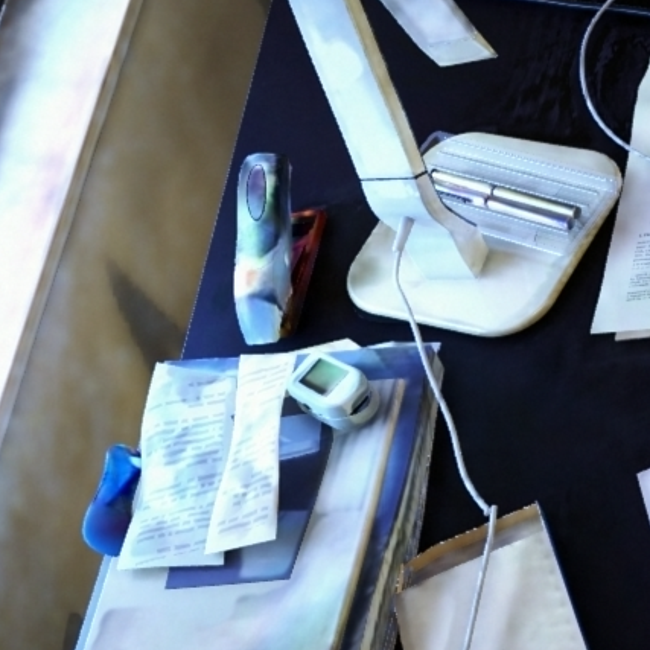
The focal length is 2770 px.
- From where the camera is, is pixel x=516, y=425 the more distant one compared to pixel x=105, y=31?
- Nope.
- Depth reading at pixel x=244, y=0 (centimetres)?
- 254 cm.
- What distance is pixel x=480, y=431 from the camera at (centimetres)?
- 190 cm.
- What is the distance between the camera and pixel x=328, y=347 (centimetres)?
- 198 cm.
